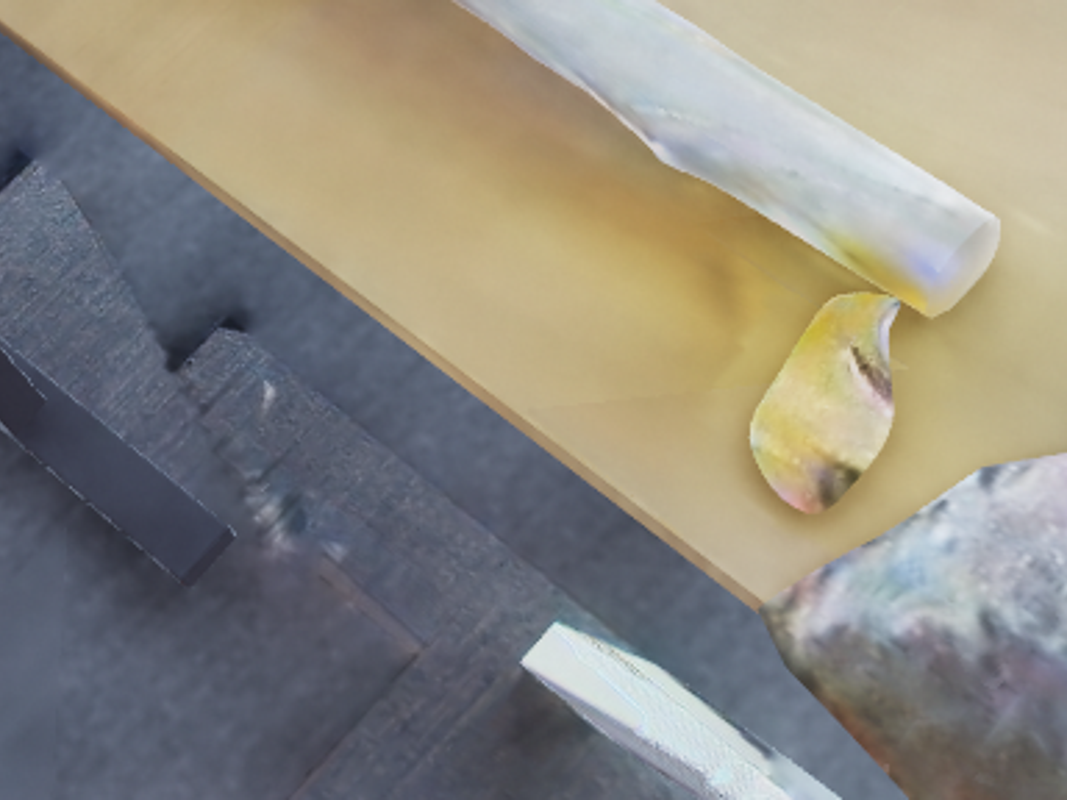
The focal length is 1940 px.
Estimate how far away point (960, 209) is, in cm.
101.5
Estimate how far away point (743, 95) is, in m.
1.060
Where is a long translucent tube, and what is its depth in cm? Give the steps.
Position in the image: (926, 218)
Edges: (694, 175), (761, 70)
Apparent span = sqrt((761 - 694)^2 + (175 - 70)^2) = 125 px
Actual span: about 6.7 cm
Distance = focal length * actual span / apparent span = 1940 * 6.7 / 125 = 104.0 cm
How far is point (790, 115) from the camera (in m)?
1.051
